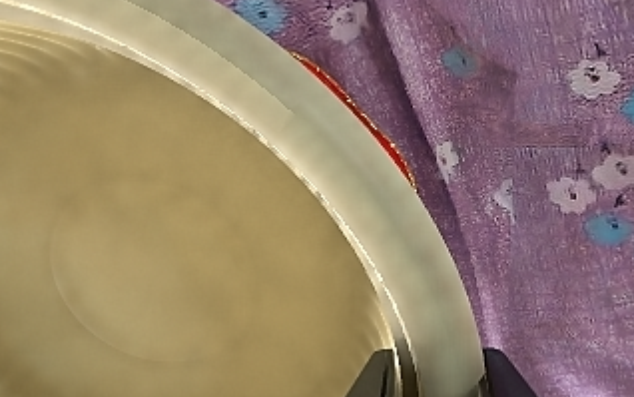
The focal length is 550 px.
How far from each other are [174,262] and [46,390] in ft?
0.183

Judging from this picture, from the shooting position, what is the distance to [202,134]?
12.2cm

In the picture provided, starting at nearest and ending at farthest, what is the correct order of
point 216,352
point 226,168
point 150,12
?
point 150,12
point 226,168
point 216,352

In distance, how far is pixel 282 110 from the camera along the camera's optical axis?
6.6cm

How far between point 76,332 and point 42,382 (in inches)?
0.76

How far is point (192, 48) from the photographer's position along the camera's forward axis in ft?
0.214

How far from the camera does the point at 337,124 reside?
0.219 ft

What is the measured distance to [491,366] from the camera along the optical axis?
3.23 inches

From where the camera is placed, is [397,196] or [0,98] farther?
[0,98]

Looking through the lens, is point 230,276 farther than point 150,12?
Yes

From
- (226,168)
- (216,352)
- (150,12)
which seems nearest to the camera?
(150,12)

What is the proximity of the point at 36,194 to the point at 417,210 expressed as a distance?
101mm

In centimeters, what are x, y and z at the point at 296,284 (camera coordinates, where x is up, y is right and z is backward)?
(-2.0, -0.4, -13.2)

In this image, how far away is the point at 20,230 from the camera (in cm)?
14.2

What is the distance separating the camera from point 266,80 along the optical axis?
6.5cm

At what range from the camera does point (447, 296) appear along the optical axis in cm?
7.2

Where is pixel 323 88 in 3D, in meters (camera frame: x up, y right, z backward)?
(0.014, 0.001, -0.068)

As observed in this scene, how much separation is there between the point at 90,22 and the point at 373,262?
44mm

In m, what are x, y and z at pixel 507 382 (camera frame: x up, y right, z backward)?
(-0.026, 0.027, -0.076)

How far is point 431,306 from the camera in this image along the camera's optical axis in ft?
0.236

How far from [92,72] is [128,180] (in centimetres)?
2.4

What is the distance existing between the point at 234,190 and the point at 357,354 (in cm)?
4.8

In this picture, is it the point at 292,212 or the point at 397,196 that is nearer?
the point at 397,196
